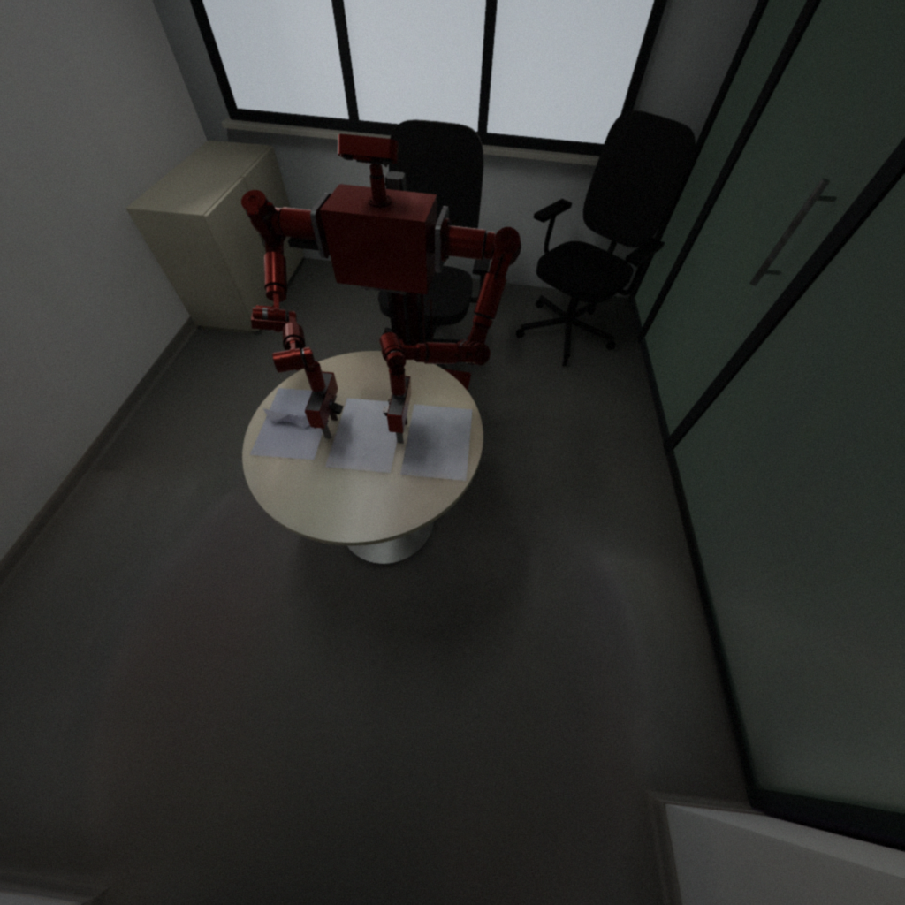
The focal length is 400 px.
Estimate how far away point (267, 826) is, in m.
1.298
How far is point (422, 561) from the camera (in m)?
1.805
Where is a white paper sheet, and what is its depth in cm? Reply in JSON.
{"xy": [435, 432], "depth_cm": 135.4}
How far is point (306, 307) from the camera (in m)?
2.806
